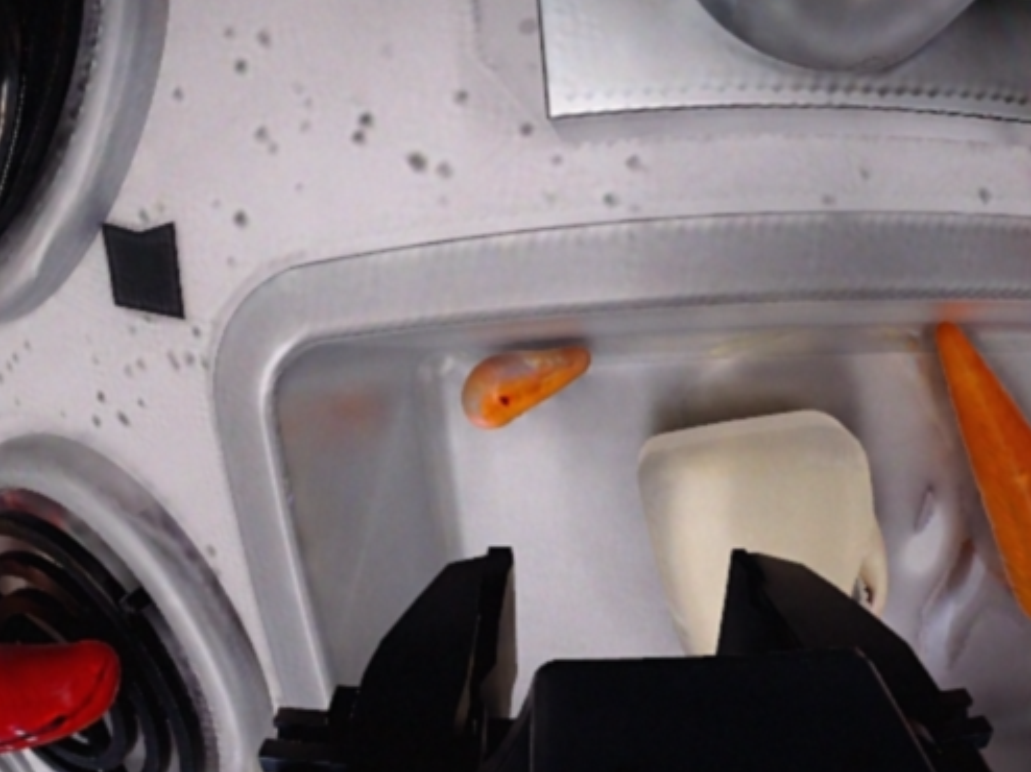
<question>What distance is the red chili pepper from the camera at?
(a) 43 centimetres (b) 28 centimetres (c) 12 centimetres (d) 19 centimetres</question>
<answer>c</answer>
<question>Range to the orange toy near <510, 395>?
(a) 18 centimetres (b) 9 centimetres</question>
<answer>a</answer>
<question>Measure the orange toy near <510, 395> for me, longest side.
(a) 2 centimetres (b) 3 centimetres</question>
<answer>b</answer>
